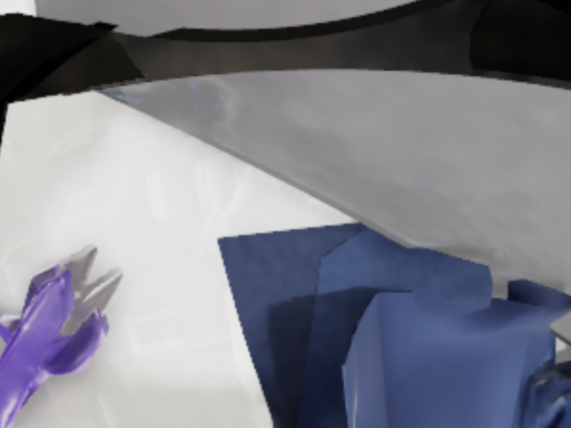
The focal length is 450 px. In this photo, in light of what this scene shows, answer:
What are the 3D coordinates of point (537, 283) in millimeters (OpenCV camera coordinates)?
(97, 24, 151)

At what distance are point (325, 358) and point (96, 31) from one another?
183 millimetres

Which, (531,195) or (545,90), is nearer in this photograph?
(545,90)

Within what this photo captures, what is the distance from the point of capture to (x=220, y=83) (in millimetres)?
124

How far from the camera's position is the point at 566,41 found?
1.5 cm

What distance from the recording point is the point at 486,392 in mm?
189

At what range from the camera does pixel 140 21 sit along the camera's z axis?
0.365ft

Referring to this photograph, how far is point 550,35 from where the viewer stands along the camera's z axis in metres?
0.015

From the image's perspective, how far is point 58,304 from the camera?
15.8cm

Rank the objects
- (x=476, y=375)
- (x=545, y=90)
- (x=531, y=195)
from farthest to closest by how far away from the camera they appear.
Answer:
(x=476, y=375) → (x=531, y=195) → (x=545, y=90)

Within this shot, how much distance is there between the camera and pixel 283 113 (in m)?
0.127

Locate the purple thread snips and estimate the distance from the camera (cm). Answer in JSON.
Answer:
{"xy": [23, 363], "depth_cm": 15.9}

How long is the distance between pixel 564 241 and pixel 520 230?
16 mm

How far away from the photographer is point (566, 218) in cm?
11.6

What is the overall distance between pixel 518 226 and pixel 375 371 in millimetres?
83

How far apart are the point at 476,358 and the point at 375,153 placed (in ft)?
0.382

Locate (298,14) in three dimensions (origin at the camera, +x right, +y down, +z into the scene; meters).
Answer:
(0.002, -0.046, 0.095)

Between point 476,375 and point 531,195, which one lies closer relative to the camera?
point 531,195
